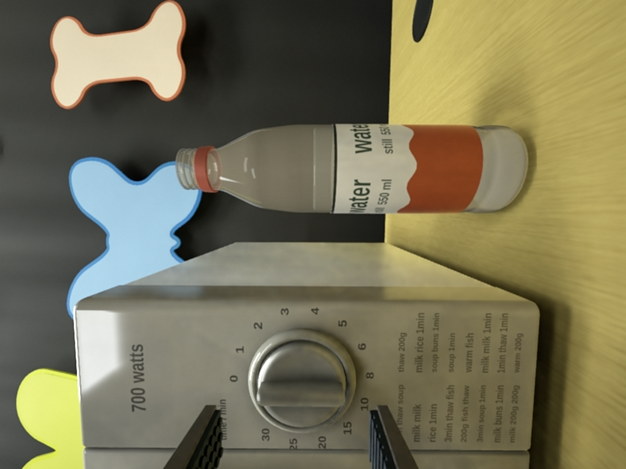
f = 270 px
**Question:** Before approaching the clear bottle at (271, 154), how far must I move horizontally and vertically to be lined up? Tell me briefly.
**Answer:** Translate 1.8 centimeters to the left and 11.8 centimeters up.

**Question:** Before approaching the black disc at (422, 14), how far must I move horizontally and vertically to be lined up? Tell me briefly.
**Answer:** Translate 13.5 centimeters to the right and 31.6 centimeters up.

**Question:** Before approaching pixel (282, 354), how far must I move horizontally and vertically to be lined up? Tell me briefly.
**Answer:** Translate 0.8 centimeters to the left and 1.7 centimeters up.

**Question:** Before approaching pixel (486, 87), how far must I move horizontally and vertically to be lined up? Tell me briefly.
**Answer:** Translate 13.6 centimeters to the right and 17.8 centimeters up.

